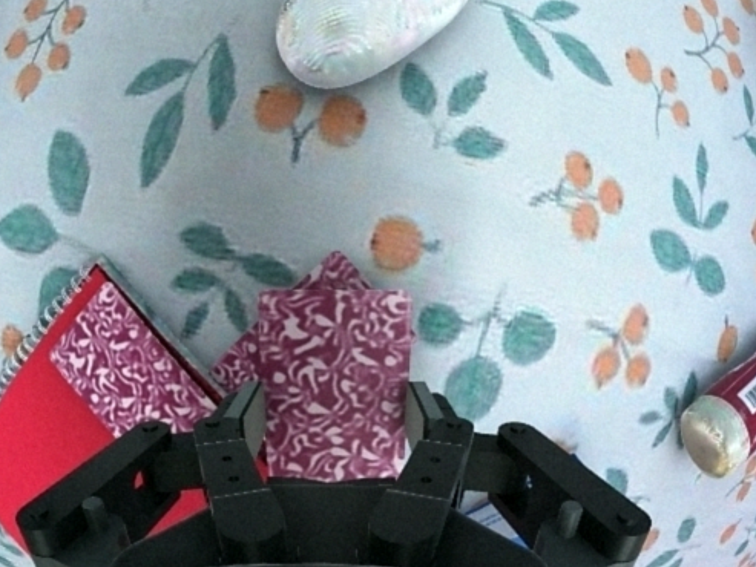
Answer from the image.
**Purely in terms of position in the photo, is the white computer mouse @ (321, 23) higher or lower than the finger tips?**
The white computer mouse @ (321, 23) is higher in the photo.

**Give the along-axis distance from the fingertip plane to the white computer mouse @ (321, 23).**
It's 0.010 meters.

